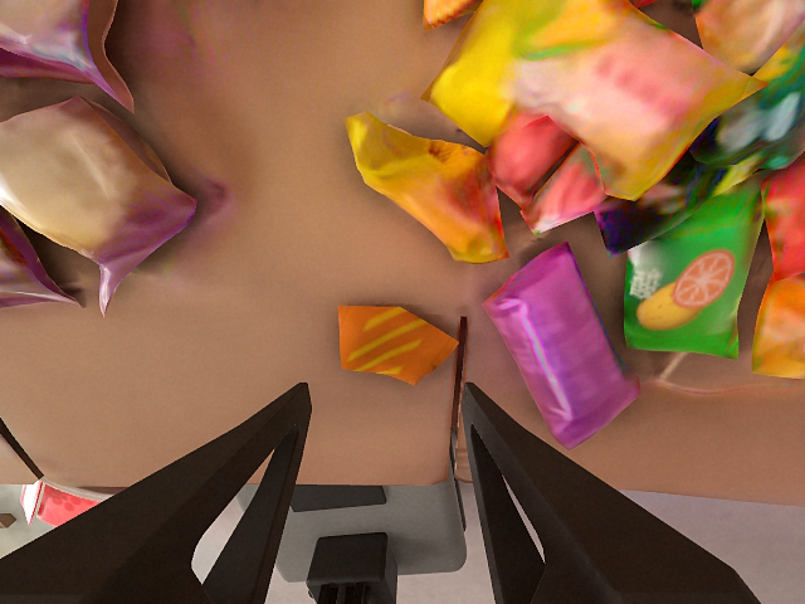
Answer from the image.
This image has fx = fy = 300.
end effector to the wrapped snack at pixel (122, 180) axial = 1.1 cm
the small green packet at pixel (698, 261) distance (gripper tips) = 11.9 cm
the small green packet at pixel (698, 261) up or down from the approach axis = up
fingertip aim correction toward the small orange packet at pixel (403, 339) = 0.6 cm right, then 1.2 cm up
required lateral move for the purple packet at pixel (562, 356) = right
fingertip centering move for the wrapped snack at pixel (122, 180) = 7.9 cm left, then 7.5 cm up
